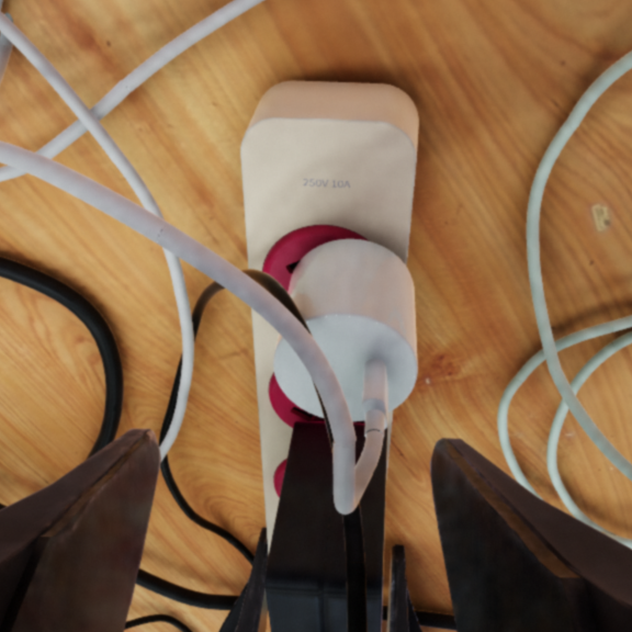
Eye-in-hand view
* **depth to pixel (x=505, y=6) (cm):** 17
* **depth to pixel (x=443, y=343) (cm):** 24
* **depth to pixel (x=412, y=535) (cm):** 31
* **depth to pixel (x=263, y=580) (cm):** 30
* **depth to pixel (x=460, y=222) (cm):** 21
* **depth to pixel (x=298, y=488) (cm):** 20
